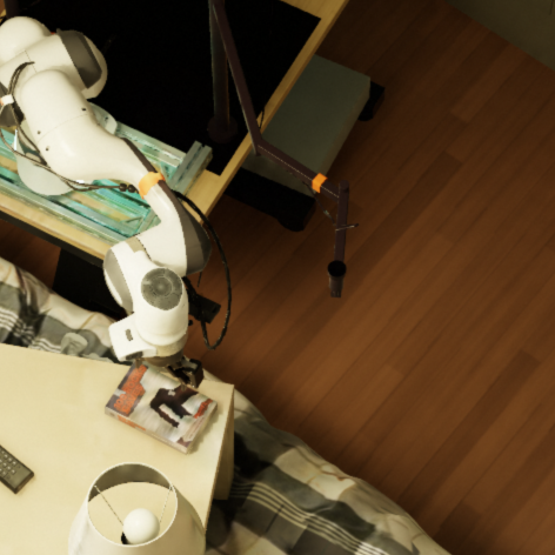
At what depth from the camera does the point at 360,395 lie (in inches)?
218.76

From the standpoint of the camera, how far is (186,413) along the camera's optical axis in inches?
170.33

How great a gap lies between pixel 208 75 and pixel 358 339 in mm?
936

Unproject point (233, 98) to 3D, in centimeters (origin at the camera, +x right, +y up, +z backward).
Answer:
(-9.0, 36.4, -492.0)

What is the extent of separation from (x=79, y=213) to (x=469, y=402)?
121.3cm

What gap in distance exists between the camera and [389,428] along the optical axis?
18.101 ft

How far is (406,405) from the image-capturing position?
554.5 cm

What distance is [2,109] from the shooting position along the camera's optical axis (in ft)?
13.451

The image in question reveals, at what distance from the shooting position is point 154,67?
195.11 inches

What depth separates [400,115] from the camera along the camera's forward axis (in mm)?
5917

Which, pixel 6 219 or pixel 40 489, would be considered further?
pixel 6 219

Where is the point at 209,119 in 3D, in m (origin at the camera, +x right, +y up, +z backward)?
(-0.137, 0.320, -4.897)

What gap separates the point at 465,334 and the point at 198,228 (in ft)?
5.659

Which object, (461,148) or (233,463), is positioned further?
(461,148)

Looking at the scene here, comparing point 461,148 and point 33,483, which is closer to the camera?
point 33,483

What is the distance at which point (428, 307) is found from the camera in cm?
566.6

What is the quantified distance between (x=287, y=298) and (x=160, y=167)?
0.929m
